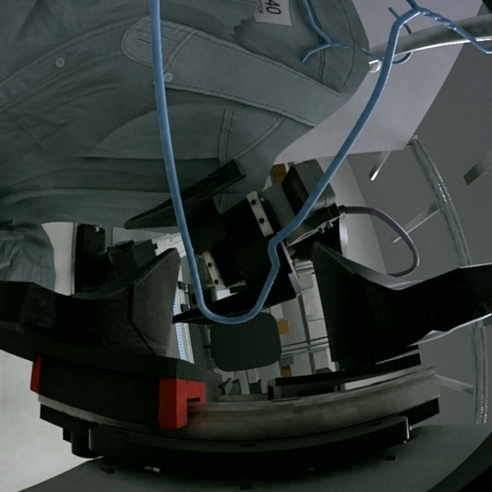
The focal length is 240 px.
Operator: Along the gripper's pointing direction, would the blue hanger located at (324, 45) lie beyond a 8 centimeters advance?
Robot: yes
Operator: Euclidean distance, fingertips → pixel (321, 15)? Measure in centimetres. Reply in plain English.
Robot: 21.6 centimeters from the fingertips.
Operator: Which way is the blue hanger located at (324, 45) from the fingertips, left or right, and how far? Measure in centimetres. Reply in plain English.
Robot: Best guess: 7.8 centimeters to the right.
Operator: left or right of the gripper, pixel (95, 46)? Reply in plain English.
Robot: For pixel (95, 46), it's left.
